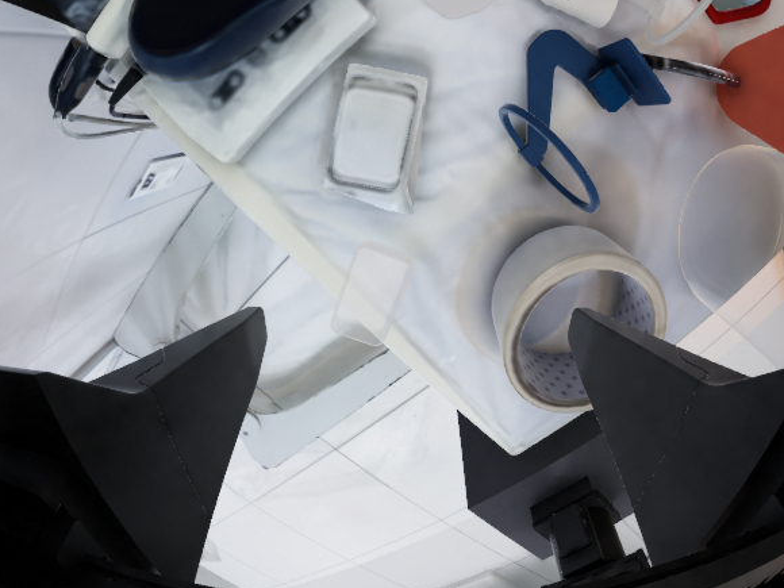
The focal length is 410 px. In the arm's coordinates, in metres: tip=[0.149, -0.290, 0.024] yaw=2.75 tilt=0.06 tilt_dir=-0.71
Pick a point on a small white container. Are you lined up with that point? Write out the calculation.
Small white container: pixel (394, 98)
Where the gripper would land: (419, 223)
Offset right in the picture ≈ -0.013 m
Offset up in the picture ≈ 0.065 m
Picture right, in the arm's axes = (cos(yaw), sin(yaw)) = (cos(2.75), sin(2.75)) = (-0.924, 0.382)
Picture up, in the arm's axes = (-sin(yaw), cos(yaw)) = (-0.382, -0.924)
Move = offset right · picture right + offset up · picture up = -0.013 · (-0.924, 0.382) + 0.065 · (-0.382, -0.924) = (-0.013, -0.065) m
New position = tip + move = (0.149, -0.290) + (-0.013, -0.065) = (0.136, -0.355) m
Distance to move = √((-0.013)² + (-0.065)²) = 0.066 m
Lined up (within 0.02 m)? 0.066 ≥ 0.02, so no
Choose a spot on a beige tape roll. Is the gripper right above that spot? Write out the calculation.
Beige tape roll: pixel (517, 279)
Where the gripper would land: (419, 223)
Offset right in the picture ≈ 0.048 m
Offset up in the picture ≈ -0.018 m
Picture right, in the arm's axes = (cos(yaw), sin(yaw)) = (cos(2.75), sin(2.75)) = (-0.924, 0.382)
Picture up, in the arm's axes = (-sin(yaw), cos(yaw)) = (-0.382, -0.924)
Move = offset right · picture right + offset up · picture up = 0.048 · (-0.924, 0.382) + (-0.018) · (-0.382, -0.924) = (-0.037, 0.035) m
New position = tip + move = (0.149, -0.290) + (-0.037, 0.035) = (0.112, -0.255) m
Distance to move = √((-0.037)² + 0.035²) = 0.051 m
Lined up (within 0.02 m)? 0.051 ≥ 0.02, so no
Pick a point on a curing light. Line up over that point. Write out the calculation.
Curing light: pixel (763, 103)
Where the gripper would land: (419, 223)
Offset right in the picture ≈ 0.171 m
Offset up in the picture ≈ 0.092 m
Picture right, in the arm's axes = (cos(yaw), sin(yaw)) = (cos(2.75), sin(2.75)) = (-0.924, 0.382)
Picture up, in the arm's axes = (-sin(yaw), cos(yaw)) = (-0.382, -0.924)
Move = offset right · picture right + offset up · picture up = 0.171 · (-0.924, 0.382) + 0.092 · (-0.382, -0.924) = (-0.193, -0.020) m
New position = tip + move = (0.149, -0.290) + (-0.193, -0.020) = (-0.044, -0.310) m
Distance to move = √((-0.193)² + (-0.020)²) = 0.194 m
Lined up already (within 0.02 m)? 0.194 ≥ 0.02, so no
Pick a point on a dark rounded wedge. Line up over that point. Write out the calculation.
Dark rounded wedge: pixel (199, 33)
Where the gripper would land: (419, 223)
Offset right in the picture ≈ -0.094 m
Offset up in the picture ≈ 0.099 m
Picture right, in the arm's axes = (cos(yaw), sin(yaw)) = (cos(2.75), sin(2.75)) = (-0.924, 0.382)
Picture up, in the arm's axes = (-sin(yaw), cos(yaw)) = (-0.382, -0.924)
Move = offset right · picture right + offset up · picture up = -0.094 · (-0.924, 0.382) + 0.099 · (-0.382, -0.924) = (0.049, -0.127) m
New position = tip + move = (0.149, -0.290) + (0.049, -0.127) = (0.198, -0.417) m
Distance to move = √(0.049² + (-0.127)²) = 0.136 m
Lined up already (within 0.02 m)? 0.136 ≥ 0.02, so no
